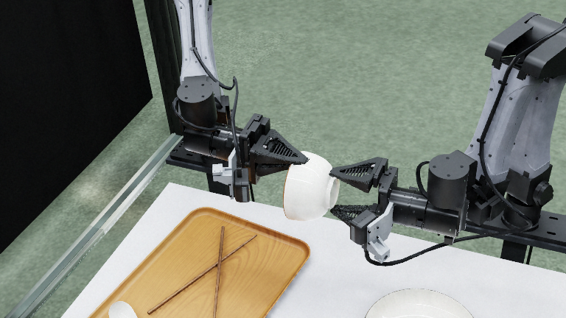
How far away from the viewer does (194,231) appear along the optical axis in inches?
51.62

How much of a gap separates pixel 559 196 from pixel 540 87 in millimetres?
1328

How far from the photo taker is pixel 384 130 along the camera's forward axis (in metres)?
2.56

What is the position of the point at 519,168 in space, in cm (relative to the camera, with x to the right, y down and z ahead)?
(38.7, 1.6, 113.4)

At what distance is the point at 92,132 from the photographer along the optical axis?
2368 millimetres

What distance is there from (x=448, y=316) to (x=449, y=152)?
1402mm

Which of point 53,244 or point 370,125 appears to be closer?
point 53,244

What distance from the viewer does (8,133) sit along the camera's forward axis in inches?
78.79

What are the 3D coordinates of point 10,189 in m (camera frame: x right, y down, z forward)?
(-0.812, 0.091, 2.061)

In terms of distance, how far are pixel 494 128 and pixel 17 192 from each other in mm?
1556

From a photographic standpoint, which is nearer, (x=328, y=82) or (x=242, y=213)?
(x=242, y=213)

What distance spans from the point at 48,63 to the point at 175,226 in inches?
40.02

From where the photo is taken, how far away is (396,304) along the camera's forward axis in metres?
1.12

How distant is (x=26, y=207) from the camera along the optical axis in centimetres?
213.9

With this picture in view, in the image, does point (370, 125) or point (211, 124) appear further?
point (370, 125)

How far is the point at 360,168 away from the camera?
1.08 m

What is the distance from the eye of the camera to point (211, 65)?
1183 mm
